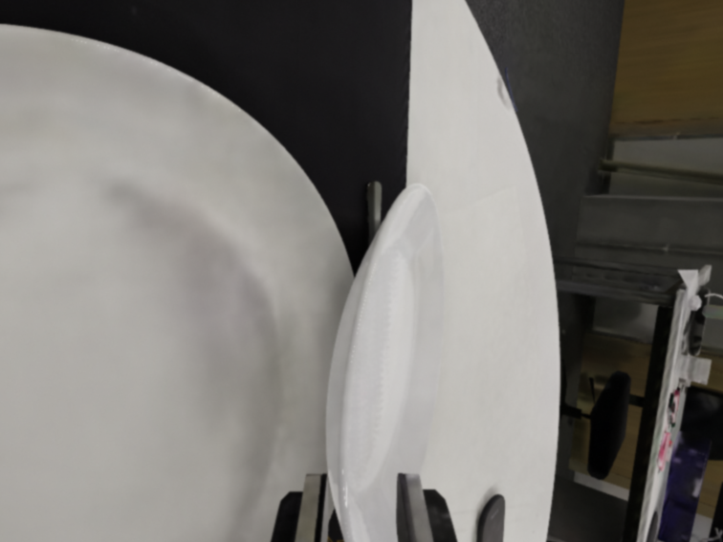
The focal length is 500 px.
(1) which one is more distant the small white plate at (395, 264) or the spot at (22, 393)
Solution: small white plate at (395, 264)
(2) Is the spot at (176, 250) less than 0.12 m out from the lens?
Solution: no
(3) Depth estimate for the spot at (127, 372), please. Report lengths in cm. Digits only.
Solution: 16.5
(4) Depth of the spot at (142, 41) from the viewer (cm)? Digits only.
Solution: 16.9
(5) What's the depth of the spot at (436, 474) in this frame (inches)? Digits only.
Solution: 15.3
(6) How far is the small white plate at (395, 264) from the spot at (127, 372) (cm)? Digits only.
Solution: 14.4
